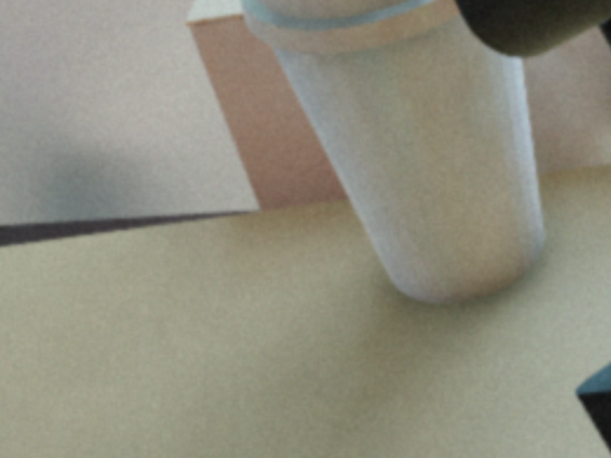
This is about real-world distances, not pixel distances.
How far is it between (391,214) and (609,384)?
37.2 cm

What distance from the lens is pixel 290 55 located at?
1.994 ft

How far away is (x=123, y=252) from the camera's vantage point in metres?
0.752

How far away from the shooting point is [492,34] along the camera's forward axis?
0.274 metres

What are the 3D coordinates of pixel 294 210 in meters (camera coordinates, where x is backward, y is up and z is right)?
(-0.740, 0.007, -0.004)

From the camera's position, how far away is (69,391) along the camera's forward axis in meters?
0.689

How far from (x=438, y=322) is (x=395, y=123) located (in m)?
0.084

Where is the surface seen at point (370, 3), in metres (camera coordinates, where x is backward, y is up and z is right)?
(-0.581, 0.069, 0.020)

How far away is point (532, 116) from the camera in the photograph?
0.737m

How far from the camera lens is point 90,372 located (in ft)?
2.278

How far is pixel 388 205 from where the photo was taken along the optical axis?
2.090 ft

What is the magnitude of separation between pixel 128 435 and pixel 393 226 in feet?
0.386

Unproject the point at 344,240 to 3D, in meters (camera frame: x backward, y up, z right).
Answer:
(-0.713, -0.004, 0.015)

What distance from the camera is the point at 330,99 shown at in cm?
61.1

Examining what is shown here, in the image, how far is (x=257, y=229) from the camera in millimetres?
737
